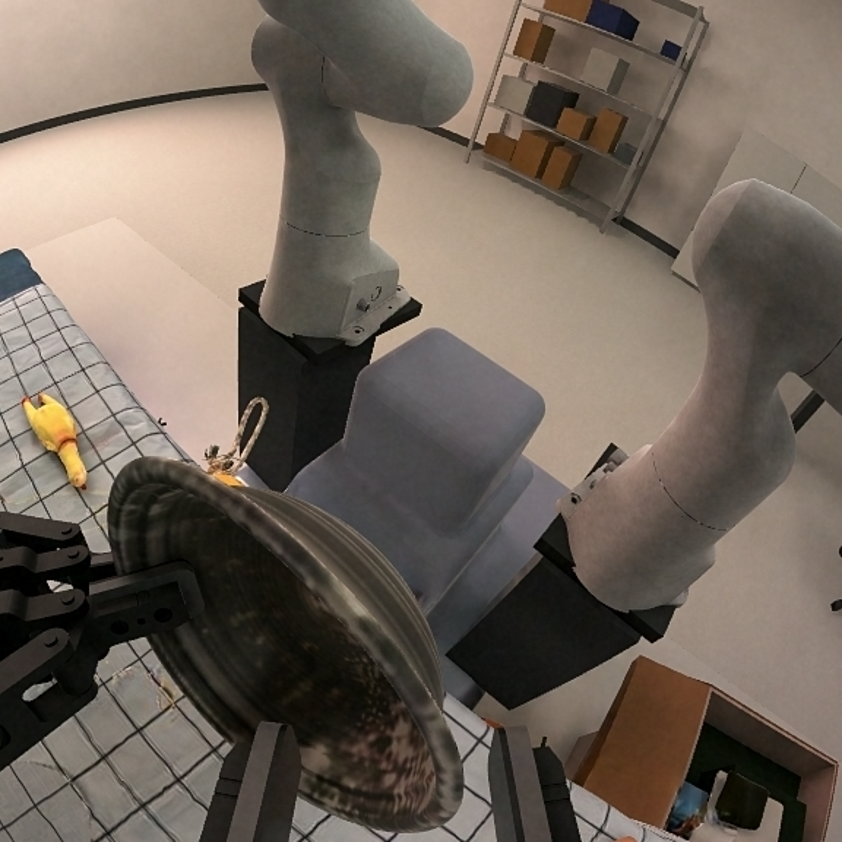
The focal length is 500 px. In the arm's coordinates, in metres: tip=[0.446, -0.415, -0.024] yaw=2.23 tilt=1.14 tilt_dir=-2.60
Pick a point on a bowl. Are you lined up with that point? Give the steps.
Bowl: pixel (367, 721)
Spot straight below the gripper: (357, 773)
Offset right in the picture ≈ 0.003 m
Offset up in the picture ≈ 0.019 m
Picture right, in the arm's axes = (cos(yaw), sin(yaw)) = (cos(2.23), sin(2.23)) = (-0.612, 0.790)
Picture up, in the arm's axes = (-sin(yaw), cos(yaw)) = (-0.790, -0.612)
Move = offset right × picture right + offset up × picture up = 0.003 × (-0.612, 0.790) + 0.019 × (-0.790, -0.612) = (-0.017, -0.009) m
Target = tip + move = (0.446, -0.415) + (-0.017, -0.009) = (0.429, -0.424) m
Length of the move = √((-0.017)² + (-0.009)²) = 0.019 m
Lined up (within 0.02 m)? 0.019 < 0.02, so yes
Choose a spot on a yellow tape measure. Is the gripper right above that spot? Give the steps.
Yellow tape measure: pixel (215, 464)
Spot straight below the gripper: (357, 773)
Offset right in the picture ≈ -0.120 m
Offset up in the picture ≈ 0.269 m
Picture right, in the arm's axes = (cos(yaw), sin(yaw)) = (cos(2.23), sin(2.23)) = (-0.612, 0.790)
Picture up, in the arm's axes = (-sin(yaw), cos(yaw)) = (-0.790, -0.612)
Move = offset right × picture right + offset up × picture up = -0.120 × (-0.612, 0.790) + 0.269 × (-0.790, -0.612) = (-0.139, -0.259) m
Target = tip + move = (0.446, -0.415) + (-0.139, -0.259) = (0.307, -0.674) m
Length of the move = √((-0.139)² + (-0.259)²) = 0.294 m
Lined up (within 0.02 m)? 0.294 ≥ 0.02, so no
